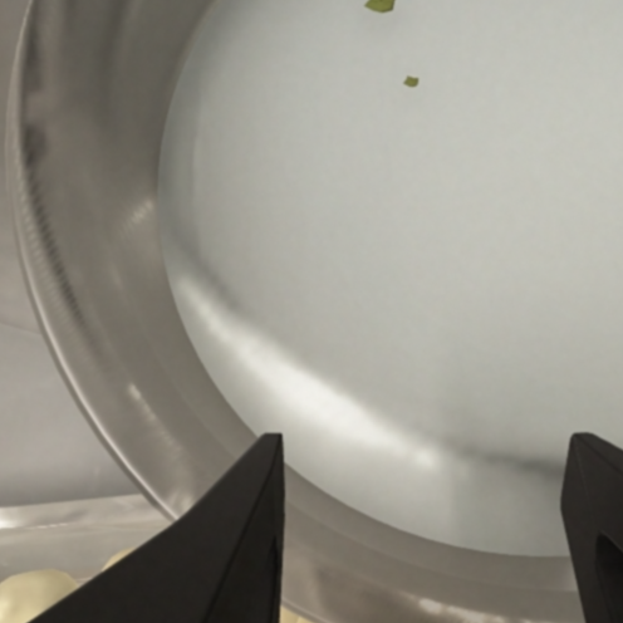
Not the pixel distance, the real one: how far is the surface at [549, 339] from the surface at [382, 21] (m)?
0.111
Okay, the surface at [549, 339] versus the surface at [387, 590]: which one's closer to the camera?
surface at [387, 590]
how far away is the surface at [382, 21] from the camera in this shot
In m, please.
0.230
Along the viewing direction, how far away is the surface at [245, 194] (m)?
0.213
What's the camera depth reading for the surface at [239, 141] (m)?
0.219
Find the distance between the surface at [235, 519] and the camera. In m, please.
0.077
